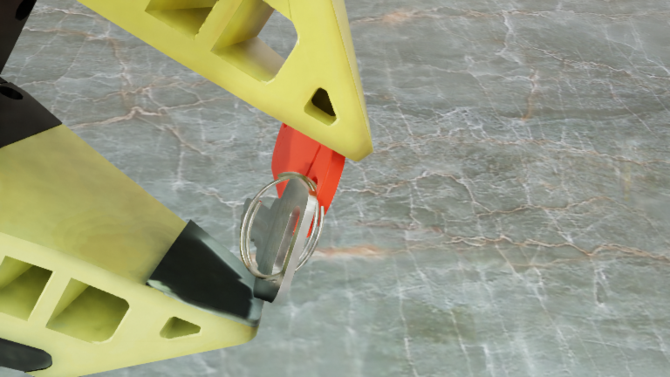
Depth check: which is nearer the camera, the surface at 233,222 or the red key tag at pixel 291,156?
The closer one is the red key tag at pixel 291,156.

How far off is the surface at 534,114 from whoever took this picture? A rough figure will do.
Close to 32 centimetres.

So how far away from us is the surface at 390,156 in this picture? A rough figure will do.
Estimated at 29 centimetres.

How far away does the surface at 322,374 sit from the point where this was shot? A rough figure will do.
Estimated at 22 centimetres.

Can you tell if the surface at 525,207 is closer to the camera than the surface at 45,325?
no

